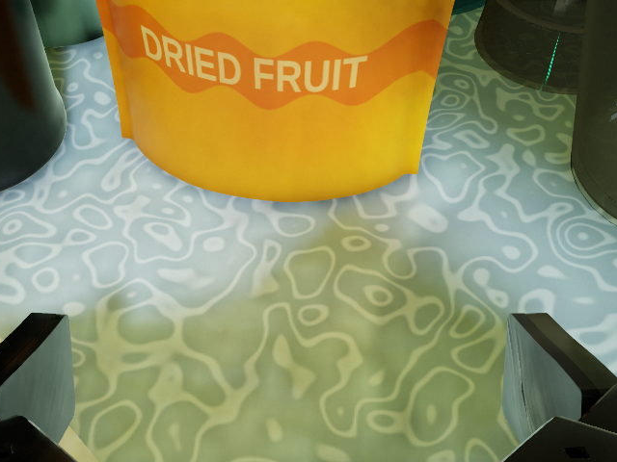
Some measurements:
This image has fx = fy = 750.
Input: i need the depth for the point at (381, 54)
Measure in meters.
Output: Looks like 0.228 meters.
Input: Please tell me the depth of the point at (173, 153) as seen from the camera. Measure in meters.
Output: Maybe 0.266 meters.
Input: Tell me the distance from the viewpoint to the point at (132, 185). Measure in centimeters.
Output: Looks like 27.3 centimeters.
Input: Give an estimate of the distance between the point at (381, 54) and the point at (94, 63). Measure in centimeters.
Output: It's about 14.9 centimeters.
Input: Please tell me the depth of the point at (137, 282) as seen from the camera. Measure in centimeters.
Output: 24.4 centimeters from the camera.
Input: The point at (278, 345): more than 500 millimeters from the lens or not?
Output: no
